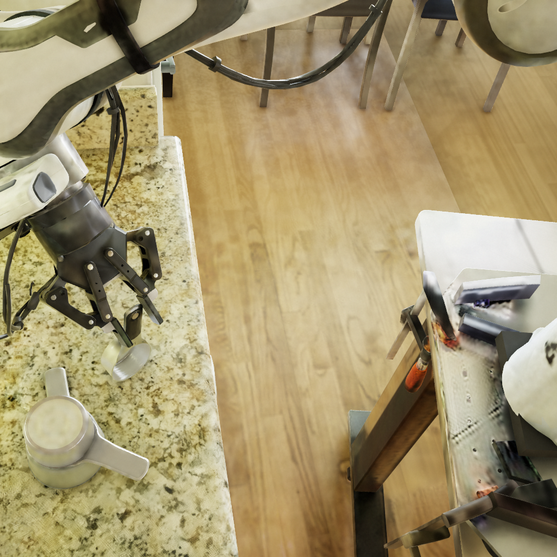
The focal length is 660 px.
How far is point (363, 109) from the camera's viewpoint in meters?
2.536

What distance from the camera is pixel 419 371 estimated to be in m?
1.062

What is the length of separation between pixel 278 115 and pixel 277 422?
1207 millimetres

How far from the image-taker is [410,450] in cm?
177.4

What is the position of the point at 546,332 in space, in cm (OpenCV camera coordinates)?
(34.0, 6.8, 83.7)

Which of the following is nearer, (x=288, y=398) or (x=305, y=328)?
(x=288, y=398)

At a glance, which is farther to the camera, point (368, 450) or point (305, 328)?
point (305, 328)

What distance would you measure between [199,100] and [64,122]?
2.003 meters

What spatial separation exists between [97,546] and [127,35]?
1.715 ft

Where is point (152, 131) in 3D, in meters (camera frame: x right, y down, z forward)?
(-0.194, -0.226, 1.016)

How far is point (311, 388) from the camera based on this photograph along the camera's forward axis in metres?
1.843

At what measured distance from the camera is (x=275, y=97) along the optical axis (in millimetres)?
2514

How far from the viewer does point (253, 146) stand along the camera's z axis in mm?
2351

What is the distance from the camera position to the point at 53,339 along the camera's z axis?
83.3 cm

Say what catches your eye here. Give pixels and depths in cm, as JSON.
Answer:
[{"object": "chair", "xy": [370, 70], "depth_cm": 241.4}, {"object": "large steel measuring cup", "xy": [79, 477], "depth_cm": 72.2}, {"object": "small steel measuring cup", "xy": [118, 361], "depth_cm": 82.3}]

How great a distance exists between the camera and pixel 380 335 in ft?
6.457

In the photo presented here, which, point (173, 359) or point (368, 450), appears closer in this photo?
point (173, 359)

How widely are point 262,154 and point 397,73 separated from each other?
59.3cm
